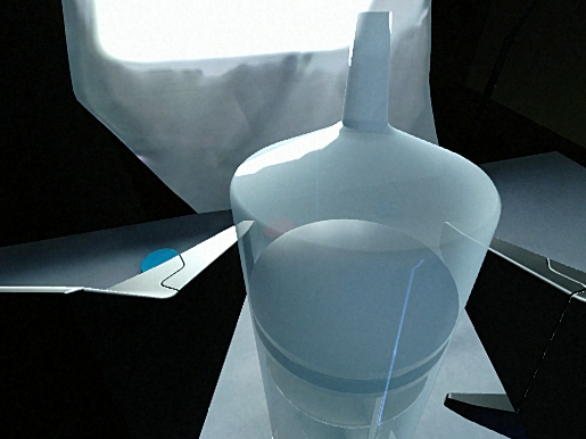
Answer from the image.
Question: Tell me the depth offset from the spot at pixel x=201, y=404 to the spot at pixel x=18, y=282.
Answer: Around 40.5 centimetres, I think.

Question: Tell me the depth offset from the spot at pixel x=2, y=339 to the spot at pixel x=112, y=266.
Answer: Around 45.1 centimetres, I think.

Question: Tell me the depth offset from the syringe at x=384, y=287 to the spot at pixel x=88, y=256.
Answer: Around 45.8 centimetres, I think.

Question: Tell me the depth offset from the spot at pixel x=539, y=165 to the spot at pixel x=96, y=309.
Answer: Around -61.8 centimetres, I think.

